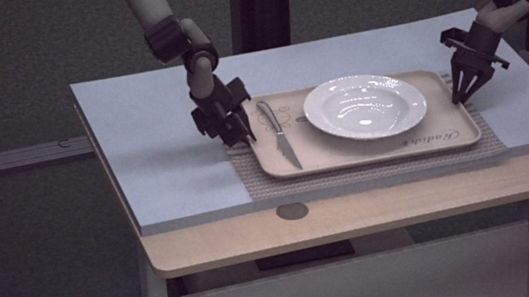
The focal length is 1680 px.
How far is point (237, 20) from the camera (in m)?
3.362
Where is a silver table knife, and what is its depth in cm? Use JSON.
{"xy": [285, 146], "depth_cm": 281.3}
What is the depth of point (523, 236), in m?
3.058
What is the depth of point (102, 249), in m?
3.758
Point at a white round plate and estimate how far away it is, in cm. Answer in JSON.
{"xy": [357, 102], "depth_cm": 291.8}
